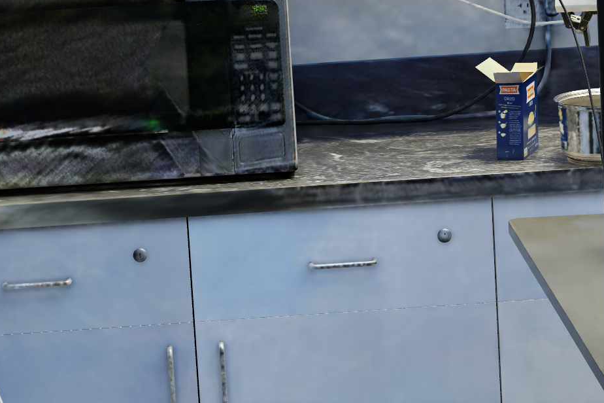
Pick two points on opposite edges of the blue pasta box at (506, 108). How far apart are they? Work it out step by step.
True size ≈ 15.0 cm
Edges: (502, 160), (509, 71)
Size in pixels = √((509 - 502)² + (160 - 71)²) = 89 px
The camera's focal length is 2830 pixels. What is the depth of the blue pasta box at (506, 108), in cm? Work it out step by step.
Distance from the camera = focal length · true size / size in pixels = 2830 · 15.0 / 89 = 477.0 cm
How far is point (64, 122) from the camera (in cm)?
449.9
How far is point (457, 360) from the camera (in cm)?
453.9
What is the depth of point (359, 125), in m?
4.988
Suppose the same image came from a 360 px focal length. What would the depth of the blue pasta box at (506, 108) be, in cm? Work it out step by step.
Distance from the camera = focal length · true size / size in pixels = 360 · 15.0 / 89 = 60.7 cm
